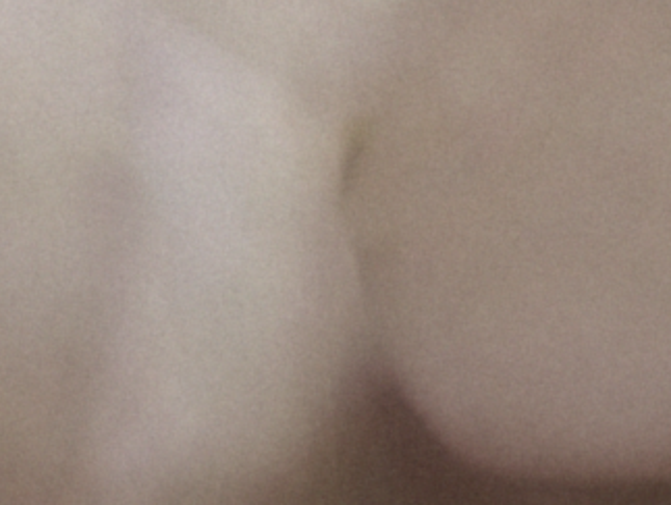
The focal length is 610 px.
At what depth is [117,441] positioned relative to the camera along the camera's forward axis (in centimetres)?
23.3

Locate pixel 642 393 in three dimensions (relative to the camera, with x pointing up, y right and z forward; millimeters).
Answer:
(-47, 107, 243)

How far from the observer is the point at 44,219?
240mm

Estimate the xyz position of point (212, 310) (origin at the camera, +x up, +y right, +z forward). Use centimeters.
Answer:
(-2.4, -5.9, 28.8)

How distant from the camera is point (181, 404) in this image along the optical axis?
0.846 ft

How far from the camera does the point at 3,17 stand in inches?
10.12

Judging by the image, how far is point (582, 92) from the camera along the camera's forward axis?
0.30 meters

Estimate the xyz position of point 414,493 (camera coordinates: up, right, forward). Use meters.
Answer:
(-0.094, 0.029, 0.271)

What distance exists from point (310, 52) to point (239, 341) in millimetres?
213

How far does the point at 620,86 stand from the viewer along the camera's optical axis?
0.29 m

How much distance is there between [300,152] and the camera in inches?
14.52

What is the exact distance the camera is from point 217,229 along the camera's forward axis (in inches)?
12.23

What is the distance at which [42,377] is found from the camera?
219 millimetres
